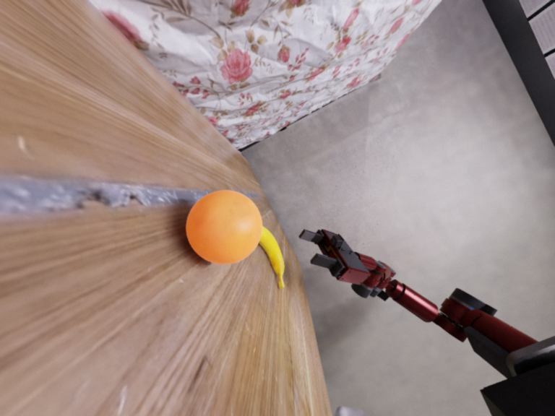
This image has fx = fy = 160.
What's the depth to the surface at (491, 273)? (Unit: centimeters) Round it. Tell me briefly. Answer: About 95 cm.
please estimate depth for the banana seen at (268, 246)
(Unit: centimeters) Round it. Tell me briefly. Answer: 39 cm.
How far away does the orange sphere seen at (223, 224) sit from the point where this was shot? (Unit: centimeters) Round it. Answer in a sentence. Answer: The depth is 14 cm.
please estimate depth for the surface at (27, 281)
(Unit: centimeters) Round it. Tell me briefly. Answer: Roughly 7 cm.
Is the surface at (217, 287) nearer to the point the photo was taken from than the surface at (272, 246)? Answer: Yes.
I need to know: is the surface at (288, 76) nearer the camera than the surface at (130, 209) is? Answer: No.
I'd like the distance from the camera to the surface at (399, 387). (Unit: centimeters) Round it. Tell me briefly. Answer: 101 cm from the camera.
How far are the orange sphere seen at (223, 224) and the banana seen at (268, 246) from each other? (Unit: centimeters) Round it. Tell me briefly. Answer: Best guess: 26 cm.
